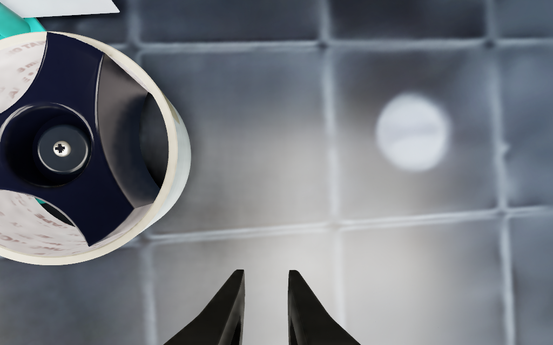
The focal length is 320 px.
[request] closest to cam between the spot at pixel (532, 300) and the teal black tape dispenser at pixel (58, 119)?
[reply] teal black tape dispenser at pixel (58, 119)
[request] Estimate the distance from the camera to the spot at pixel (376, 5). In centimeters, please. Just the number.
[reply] 18.5
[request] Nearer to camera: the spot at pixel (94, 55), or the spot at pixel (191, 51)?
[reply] spot at pixel (94, 55)
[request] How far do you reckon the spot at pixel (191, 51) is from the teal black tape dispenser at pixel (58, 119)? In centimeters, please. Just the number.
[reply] 7.5
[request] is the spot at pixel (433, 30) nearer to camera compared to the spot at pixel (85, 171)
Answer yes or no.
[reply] No
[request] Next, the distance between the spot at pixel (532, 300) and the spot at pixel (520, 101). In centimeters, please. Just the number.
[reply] 12.0
